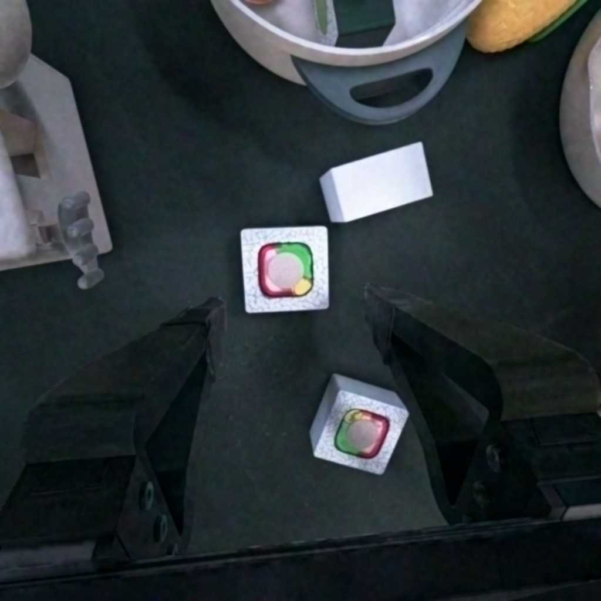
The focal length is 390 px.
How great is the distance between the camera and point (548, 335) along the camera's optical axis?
0.688 feet

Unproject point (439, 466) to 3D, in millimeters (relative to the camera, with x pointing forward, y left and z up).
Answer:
(103, -37, -44)

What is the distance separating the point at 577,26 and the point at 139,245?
227mm

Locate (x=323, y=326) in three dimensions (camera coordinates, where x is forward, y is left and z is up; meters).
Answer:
(0.199, -0.012, -0.013)

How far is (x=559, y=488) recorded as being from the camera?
6.3 centimetres

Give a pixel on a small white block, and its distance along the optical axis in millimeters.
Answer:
(405, 172), 151 millimeters

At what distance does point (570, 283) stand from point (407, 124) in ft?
0.393

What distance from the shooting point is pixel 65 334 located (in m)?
0.190

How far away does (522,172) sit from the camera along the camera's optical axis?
191 millimetres

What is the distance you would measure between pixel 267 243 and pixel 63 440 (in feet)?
0.373

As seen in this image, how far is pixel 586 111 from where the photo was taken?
0.513ft

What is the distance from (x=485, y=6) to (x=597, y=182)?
0.086 meters

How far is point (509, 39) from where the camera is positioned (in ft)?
0.515

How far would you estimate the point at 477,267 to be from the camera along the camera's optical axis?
199 mm

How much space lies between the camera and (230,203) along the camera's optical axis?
183 mm

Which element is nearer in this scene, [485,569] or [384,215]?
[485,569]

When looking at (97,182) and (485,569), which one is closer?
(485,569)

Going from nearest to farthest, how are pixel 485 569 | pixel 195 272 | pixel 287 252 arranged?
pixel 485 569 < pixel 287 252 < pixel 195 272
